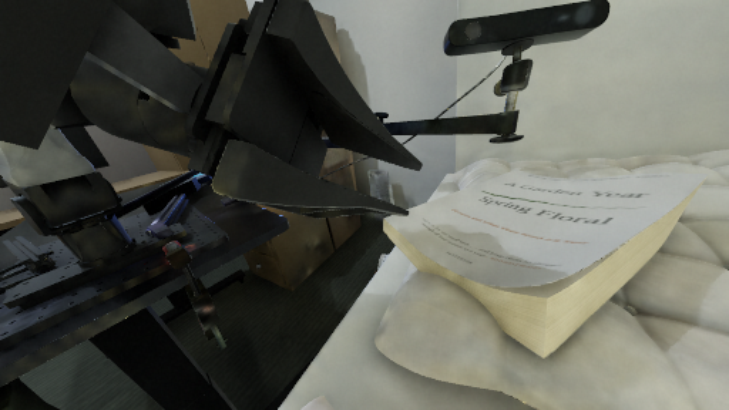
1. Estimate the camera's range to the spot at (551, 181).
roughly 239 millimeters
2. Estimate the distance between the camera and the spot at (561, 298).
roughly 93 millimeters
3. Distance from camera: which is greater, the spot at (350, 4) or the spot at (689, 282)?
the spot at (350, 4)
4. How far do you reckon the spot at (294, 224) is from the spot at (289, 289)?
roughly 409 millimeters
